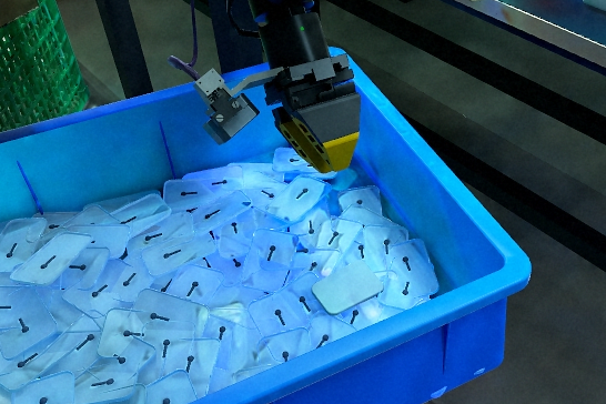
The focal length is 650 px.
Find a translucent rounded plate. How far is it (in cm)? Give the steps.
Pixel: (42, 260)
Endpoints: (25, 283), (84, 233)
Span in the image = √((84 - 25)² + (283 - 233)²) = 77 px
True span ≈ 7.8 cm
Distance = focal length × true span / span in the image = 650 × 7.8 / 77 = 65.8 cm
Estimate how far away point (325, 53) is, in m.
0.588
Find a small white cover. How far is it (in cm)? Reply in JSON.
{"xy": [341, 293], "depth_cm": 66.3}
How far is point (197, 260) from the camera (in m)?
0.710
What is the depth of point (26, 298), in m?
0.657
